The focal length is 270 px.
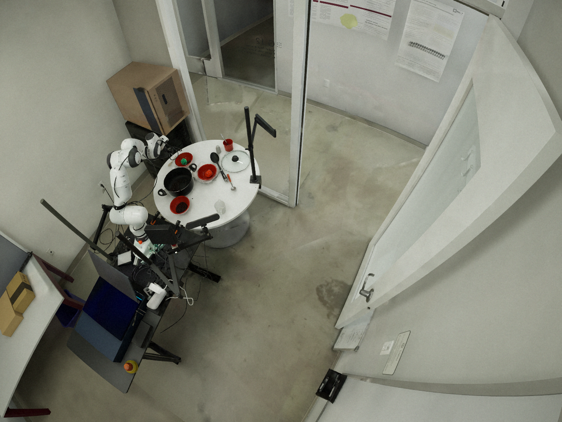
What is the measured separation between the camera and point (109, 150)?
7.911 feet

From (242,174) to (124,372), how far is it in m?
1.71

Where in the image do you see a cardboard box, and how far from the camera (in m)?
(155, 92), 1.820 m

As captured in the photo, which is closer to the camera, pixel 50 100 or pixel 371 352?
pixel 371 352

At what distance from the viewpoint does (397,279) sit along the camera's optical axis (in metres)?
1.03

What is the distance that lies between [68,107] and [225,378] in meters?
2.71

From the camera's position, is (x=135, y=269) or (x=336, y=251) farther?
(x=336, y=251)

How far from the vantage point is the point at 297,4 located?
1.14 m

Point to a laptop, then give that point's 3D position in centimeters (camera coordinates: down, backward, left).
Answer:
(114, 296), at (54.0, -144.0, 104.8)

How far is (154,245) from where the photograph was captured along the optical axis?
5.430ft

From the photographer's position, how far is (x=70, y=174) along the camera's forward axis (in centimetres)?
205.8

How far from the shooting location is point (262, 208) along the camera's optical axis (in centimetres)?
286.2

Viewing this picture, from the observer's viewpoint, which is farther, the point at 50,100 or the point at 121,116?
the point at 121,116

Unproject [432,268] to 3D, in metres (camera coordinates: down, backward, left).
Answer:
(0.188, -0.790, -0.496)

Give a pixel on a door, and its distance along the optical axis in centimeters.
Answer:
(399,251), 129.4 centimeters

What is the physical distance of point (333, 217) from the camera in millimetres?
2799

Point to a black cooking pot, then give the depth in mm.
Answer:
(188, 175), 2160 mm

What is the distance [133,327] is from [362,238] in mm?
2192

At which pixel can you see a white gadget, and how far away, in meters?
(153, 300), 1.414 meters

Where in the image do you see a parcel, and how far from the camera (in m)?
(18, 318), 1.421 m

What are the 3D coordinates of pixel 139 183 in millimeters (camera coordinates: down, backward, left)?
(-342, -3030, 1734)

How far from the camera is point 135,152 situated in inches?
52.82

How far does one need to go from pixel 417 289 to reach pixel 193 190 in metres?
1.74
